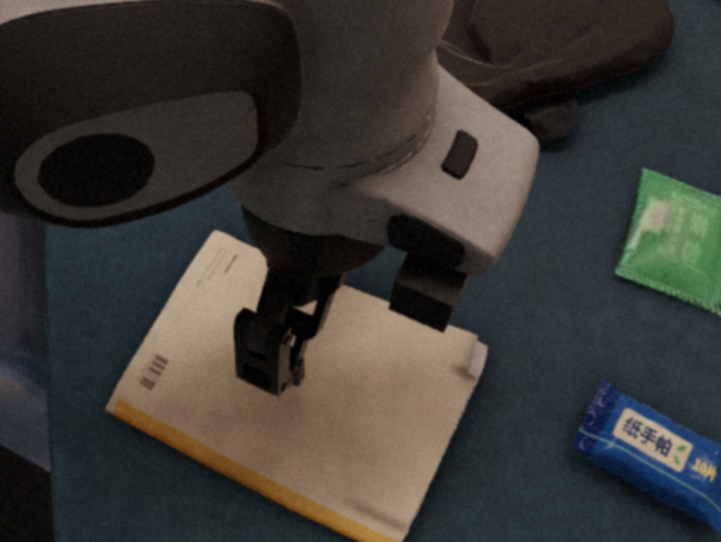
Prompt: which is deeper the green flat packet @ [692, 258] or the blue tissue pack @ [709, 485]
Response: the green flat packet

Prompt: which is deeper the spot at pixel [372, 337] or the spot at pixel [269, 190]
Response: the spot at pixel [372, 337]

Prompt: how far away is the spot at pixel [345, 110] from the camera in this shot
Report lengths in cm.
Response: 25.0cm

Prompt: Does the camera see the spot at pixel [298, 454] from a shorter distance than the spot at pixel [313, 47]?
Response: nope

